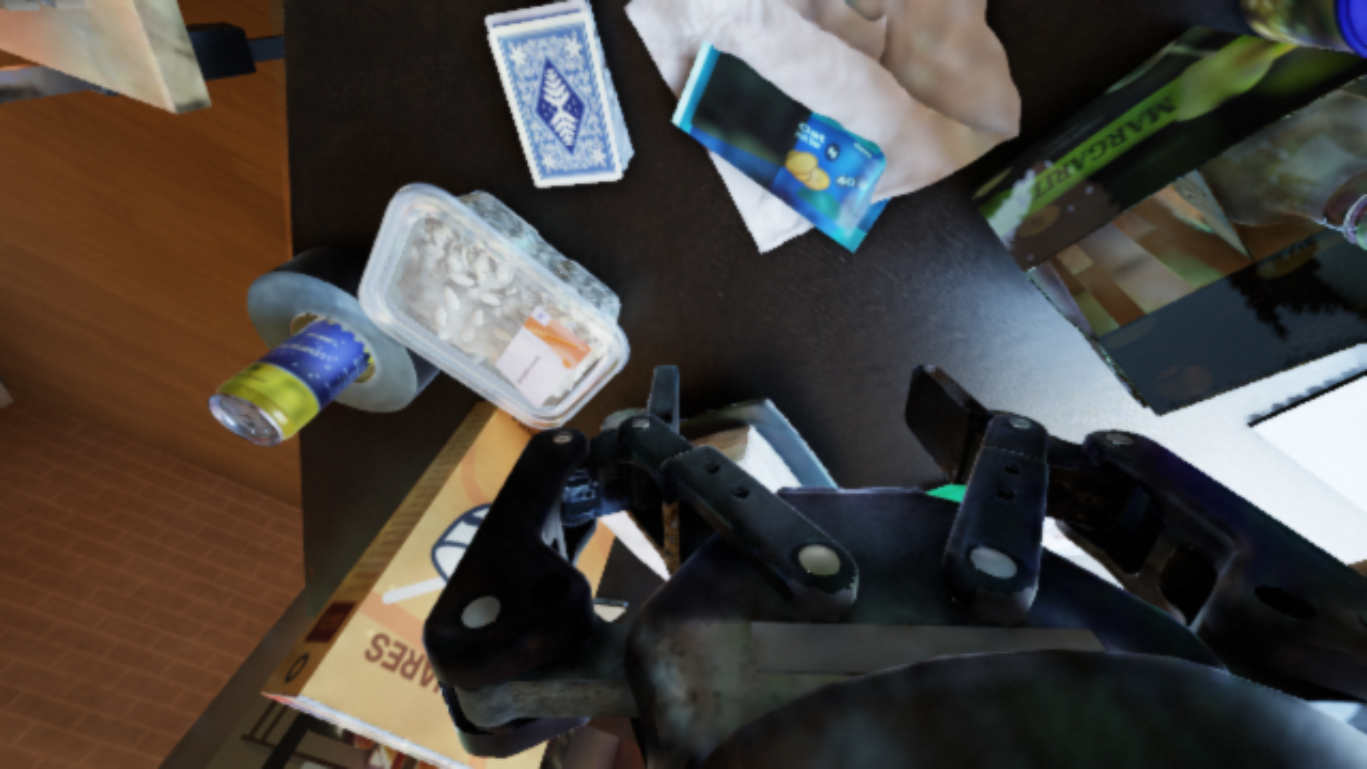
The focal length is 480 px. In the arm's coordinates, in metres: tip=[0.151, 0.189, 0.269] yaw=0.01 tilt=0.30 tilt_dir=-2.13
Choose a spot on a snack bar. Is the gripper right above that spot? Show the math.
Snack bar: pixel (780, 148)
Spot straight below the gripper: (796, 201)
Error right in the image ≈ -0.013 m
Error up in the image ≈ 0.031 m
Image right, in the arm's axes = (cos(yaw), sin(yaw)) = (cos(0.01), sin(0.01)) = (1.000, 0.010)
Image up, in the arm's axes = (-sin(yaw), cos(yaw)) = (-0.010, 1.000)
Move = error right × image right + error up × image up = -0.013 × (1.000, 0.010) + 0.031 × (-0.010, 1.000) = (-0.013, 0.031) m
New position = tip + move = (0.151, 0.189) + (-0.013, 0.031) = (0.138, 0.220) m
Length of the move = √((-0.013)² + 0.031²) = 0.034 m
Lined up (within 0.02 m)? 0.034 ≥ 0.02, so no
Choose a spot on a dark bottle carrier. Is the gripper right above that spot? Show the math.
Dark bottle carrier: pixel (1201, 306)
Spot straight below the gripper: (796, 201)
Error right in the image ≈ 0.170 m
Error up in the image ≈ -0.003 m
Image right, in the arm's axes = (cos(yaw), sin(yaw)) = (cos(0.01), sin(0.01)) = (1.000, 0.010)
Image up, in the arm's axes = (-sin(yaw), cos(yaw)) = (-0.010, 1.000)
Move = error right × image right + error up × image up = 0.170 × (1.000, 0.010) + (-0.003) × (-0.010, 1.000) = (0.170, -0.001) m
New position = tip + move = (0.151, 0.189) + (0.170, -0.001) = (0.321, 0.188) m
Length of the move = √(0.170² + (-0.001)²) = 0.170 m
Lined up (within 0.02 m)? 0.170 ≥ 0.02, so no
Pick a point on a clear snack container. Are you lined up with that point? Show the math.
Clear snack container: pixel (515, 315)
Spot straight below the gripper: (796, 201)
Error right in the image ≈ -0.189 m
Error up in the image ≈ -0.071 m
Image right, in the arm's axes = (cos(yaw), sin(yaw)) = (cos(0.01), sin(0.01)) = (1.000, 0.010)
Image up, in the arm's axes = (-sin(yaw), cos(yaw)) = (-0.010, 1.000)
Move = error right × image right + error up × image up = -0.189 × (1.000, 0.010) + (-0.071) × (-0.010, 1.000) = (-0.188, -0.073) m
New position = tip + move = (0.151, 0.189) + (-0.188, -0.073) = (-0.037, 0.116) m
Length of the move = √((-0.188)² + (-0.073)²) = 0.202 m
Lined up (within 0.02 m)? 0.202 ≥ 0.02, so no
